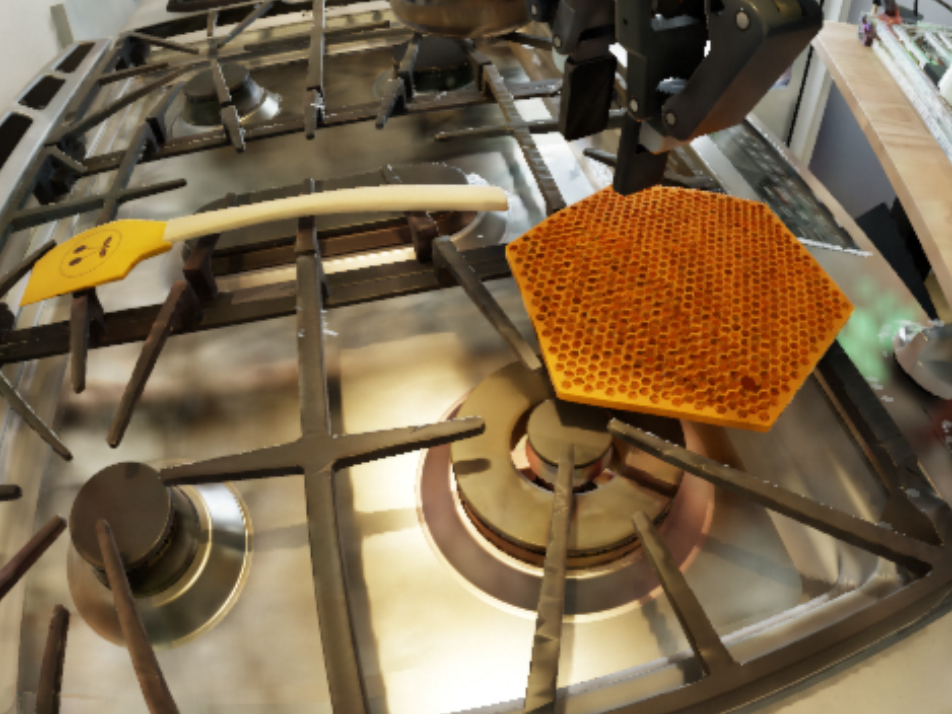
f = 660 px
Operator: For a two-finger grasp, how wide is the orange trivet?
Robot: 174 mm
